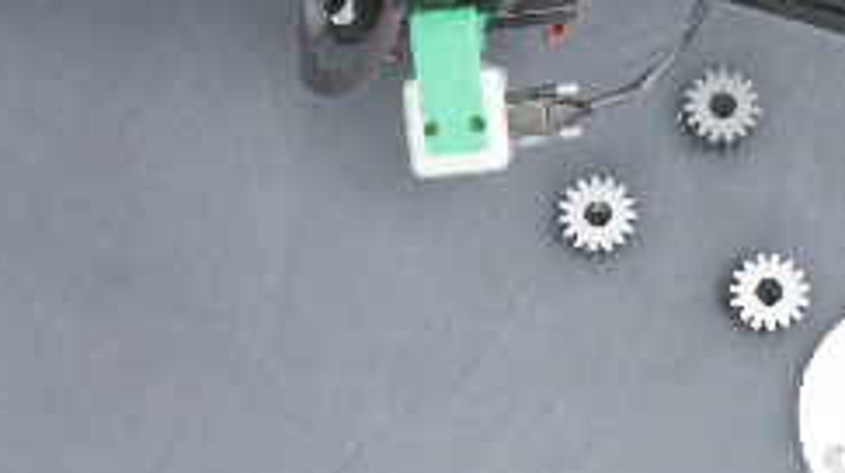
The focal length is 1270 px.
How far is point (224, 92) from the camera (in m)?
0.743
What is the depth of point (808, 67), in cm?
72.4
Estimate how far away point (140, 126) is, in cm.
74.2
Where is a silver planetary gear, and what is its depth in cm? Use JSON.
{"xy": [731, 99], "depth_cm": 70.3}
